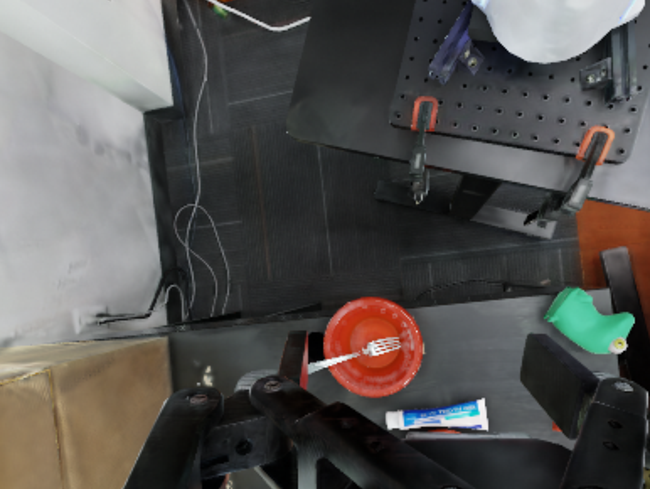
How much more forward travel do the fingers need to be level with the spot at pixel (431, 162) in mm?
411 mm.
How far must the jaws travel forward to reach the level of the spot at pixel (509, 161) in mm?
388 mm.
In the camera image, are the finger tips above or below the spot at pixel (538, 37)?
Below.
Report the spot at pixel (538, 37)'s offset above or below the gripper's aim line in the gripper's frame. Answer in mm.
192 mm up.
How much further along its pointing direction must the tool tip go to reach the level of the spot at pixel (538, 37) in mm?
335 mm.
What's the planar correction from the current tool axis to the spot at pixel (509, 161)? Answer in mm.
202 mm right, 64 mm up.
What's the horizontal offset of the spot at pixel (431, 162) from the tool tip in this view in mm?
104 mm right.
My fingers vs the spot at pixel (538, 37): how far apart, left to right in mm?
194 mm right.
